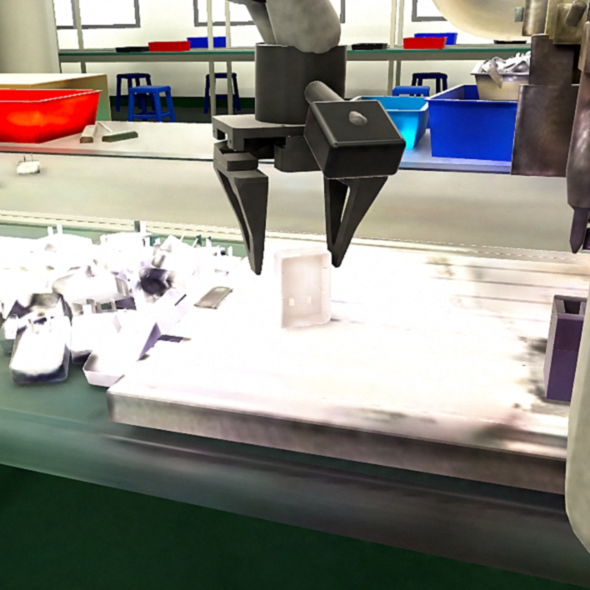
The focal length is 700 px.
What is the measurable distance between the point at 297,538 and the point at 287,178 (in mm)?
736

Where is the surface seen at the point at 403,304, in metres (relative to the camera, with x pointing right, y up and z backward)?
(0.081, -0.007, -0.533)

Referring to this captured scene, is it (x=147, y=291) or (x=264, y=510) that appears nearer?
(x=264, y=510)

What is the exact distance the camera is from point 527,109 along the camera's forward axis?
395mm

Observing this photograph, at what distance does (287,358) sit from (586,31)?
24.5 cm

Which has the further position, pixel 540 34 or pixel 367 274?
pixel 367 274

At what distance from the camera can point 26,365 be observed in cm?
47.4

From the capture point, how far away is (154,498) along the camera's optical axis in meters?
1.53

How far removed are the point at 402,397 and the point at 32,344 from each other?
264 mm

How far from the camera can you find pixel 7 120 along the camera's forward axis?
147.0 cm

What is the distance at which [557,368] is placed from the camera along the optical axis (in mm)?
394

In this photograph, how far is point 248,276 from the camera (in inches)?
23.32

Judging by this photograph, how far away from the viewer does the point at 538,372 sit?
43.2cm

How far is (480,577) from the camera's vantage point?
1330 millimetres

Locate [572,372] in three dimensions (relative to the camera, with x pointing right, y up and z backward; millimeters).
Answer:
(151, -42, -392)

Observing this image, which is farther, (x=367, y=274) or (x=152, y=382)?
(x=367, y=274)

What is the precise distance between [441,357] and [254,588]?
0.99 metres
